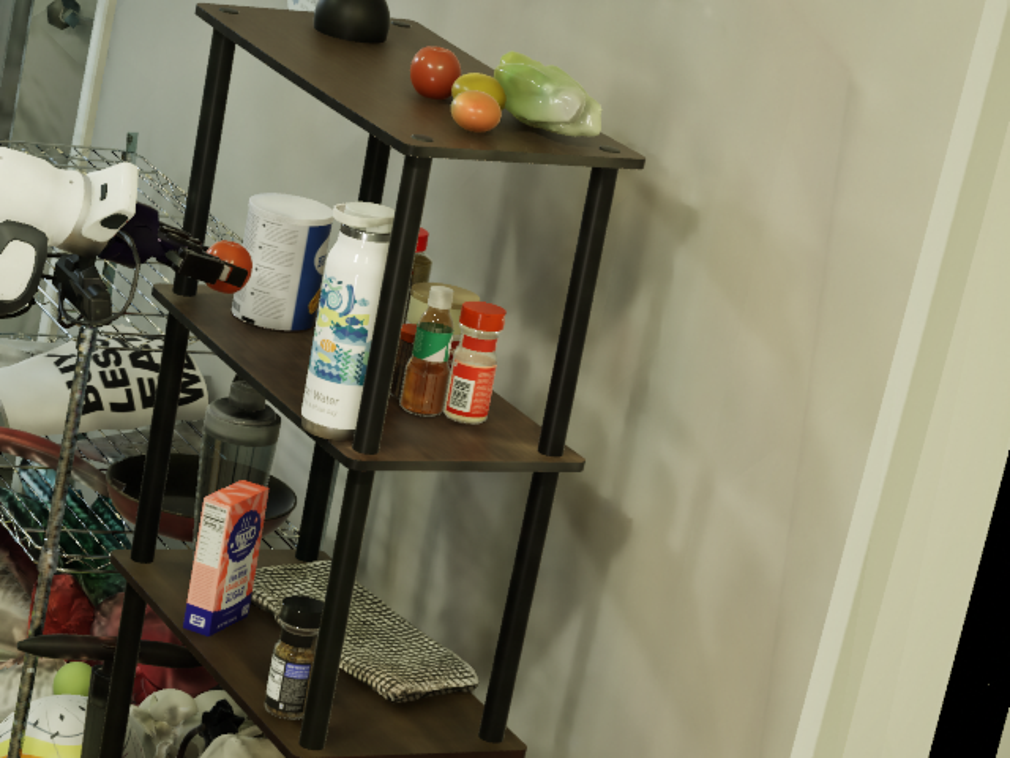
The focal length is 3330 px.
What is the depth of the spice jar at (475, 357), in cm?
370.9
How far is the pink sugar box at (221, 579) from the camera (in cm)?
393.2
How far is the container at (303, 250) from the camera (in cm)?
406.3
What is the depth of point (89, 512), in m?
5.028
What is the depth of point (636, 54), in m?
3.846
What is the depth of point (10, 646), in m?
4.755
